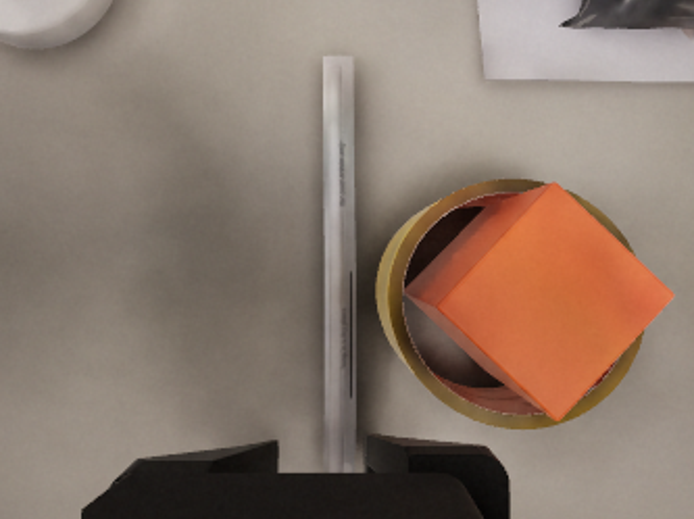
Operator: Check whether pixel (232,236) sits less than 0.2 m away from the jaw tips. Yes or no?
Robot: Yes.
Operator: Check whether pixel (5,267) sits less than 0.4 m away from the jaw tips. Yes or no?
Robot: Yes.
